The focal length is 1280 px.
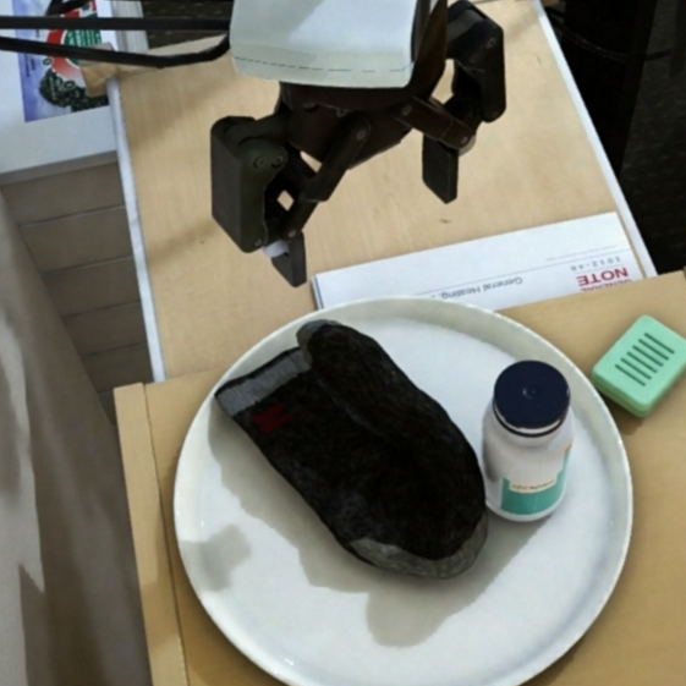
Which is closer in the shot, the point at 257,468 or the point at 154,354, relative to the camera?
the point at 257,468

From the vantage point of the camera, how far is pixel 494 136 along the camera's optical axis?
94.9 centimetres

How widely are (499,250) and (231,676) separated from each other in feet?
1.148

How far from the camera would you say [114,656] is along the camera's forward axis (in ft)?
3.759

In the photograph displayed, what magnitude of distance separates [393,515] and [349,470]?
3.9cm

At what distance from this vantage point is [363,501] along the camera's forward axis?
72.7cm

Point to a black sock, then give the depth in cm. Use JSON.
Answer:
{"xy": [407, 446], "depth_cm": 73.7}

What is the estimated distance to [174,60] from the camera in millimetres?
493

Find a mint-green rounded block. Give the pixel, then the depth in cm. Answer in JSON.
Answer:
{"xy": [646, 376], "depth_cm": 77.2}

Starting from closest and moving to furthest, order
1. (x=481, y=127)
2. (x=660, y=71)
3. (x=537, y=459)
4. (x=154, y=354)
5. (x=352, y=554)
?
(x=537, y=459)
(x=352, y=554)
(x=154, y=354)
(x=481, y=127)
(x=660, y=71)

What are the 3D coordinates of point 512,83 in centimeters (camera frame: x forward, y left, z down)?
(97.5, -12.9, -19.7)

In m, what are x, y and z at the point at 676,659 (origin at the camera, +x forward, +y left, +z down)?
(0.695, -0.182, 0.173)

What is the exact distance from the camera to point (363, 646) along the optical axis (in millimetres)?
704

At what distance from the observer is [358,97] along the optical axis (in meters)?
0.523

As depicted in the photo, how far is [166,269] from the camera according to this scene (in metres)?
0.904

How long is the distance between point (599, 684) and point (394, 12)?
1.335 ft

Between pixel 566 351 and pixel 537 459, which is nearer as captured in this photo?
pixel 537 459

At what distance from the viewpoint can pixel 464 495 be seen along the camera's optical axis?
0.694 meters

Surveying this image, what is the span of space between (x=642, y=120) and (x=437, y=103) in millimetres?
1322
